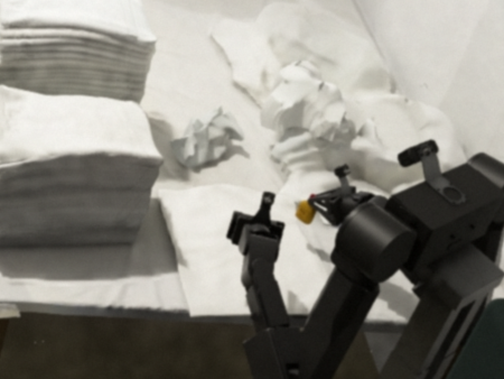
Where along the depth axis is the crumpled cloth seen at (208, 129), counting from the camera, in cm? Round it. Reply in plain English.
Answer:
Estimated at 302 centimeters.
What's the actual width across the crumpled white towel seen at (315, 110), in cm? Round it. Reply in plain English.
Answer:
It measures about 20 centimeters.
